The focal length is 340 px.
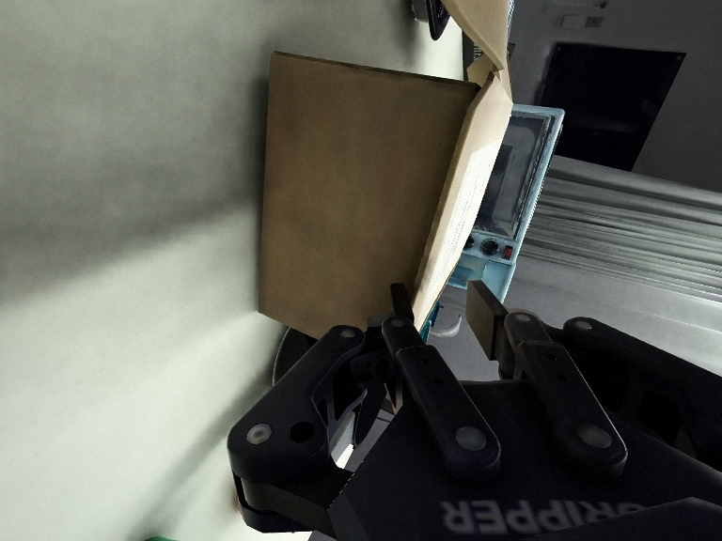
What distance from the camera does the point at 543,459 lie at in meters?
0.074

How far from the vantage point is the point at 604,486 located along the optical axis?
6.8 cm

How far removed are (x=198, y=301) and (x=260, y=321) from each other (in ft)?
0.225

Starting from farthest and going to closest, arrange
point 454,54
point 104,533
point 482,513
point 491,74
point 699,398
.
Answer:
point 454,54
point 104,533
point 491,74
point 699,398
point 482,513

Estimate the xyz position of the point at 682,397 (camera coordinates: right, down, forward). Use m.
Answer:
(0.085, 0.033, 0.091)

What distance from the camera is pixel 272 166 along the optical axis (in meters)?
0.195

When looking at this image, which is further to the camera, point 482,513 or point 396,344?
point 396,344

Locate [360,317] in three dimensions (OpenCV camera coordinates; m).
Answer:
(0.000, 0.028, 0.206)

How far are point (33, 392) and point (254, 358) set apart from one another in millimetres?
140

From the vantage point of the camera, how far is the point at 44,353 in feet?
0.409

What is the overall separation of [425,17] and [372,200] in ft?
0.949

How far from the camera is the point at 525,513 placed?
63 millimetres

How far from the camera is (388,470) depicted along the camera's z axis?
7.3 centimetres

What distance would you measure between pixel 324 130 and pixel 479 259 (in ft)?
2.610

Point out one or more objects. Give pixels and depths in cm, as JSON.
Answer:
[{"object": "brown cardboard box", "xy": [366, 150], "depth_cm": 16.9}]

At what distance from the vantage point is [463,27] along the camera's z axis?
85 mm

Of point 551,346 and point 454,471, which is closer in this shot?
point 454,471

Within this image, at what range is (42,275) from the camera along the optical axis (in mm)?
118
